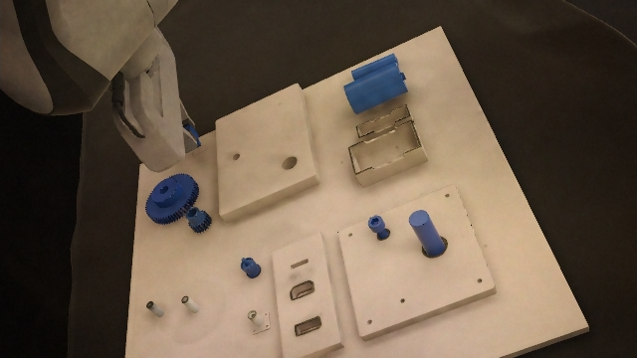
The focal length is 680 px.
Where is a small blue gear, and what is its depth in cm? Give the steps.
Pixel: (196, 216)
Edge pixels: (188, 209), (206, 228)
Size in pixels = √((206 − 188)² + (228 − 209)²) = 26 px
Actual size ≈ 2.7 cm
Depth = focal length × actual size / size in pixels = 680 × 2.7 / 26 = 70.6 cm
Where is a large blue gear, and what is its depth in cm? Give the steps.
Pixel: (158, 208)
Edge pixels: (151, 219), (192, 178)
Size in pixels = √((192 − 151)² + (219 − 178)²) = 58 px
Actual size ≈ 6.2 cm
Depth = focal length × actual size / size in pixels = 680 × 6.2 / 58 = 72.7 cm
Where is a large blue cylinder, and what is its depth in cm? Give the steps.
Pixel: (391, 77)
Edge pixels: (348, 101), (405, 75)
Size in pixels = √((405 − 348)² + (101 − 75)²) = 63 px
Actual size ≈ 6.2 cm
Depth = focal length × actual size / size in pixels = 680 × 6.2 / 63 = 66.9 cm
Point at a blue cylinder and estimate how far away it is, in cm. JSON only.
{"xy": [424, 221], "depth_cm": 51.5}
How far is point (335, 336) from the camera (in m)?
0.533
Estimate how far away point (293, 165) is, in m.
0.693
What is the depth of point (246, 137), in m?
0.735
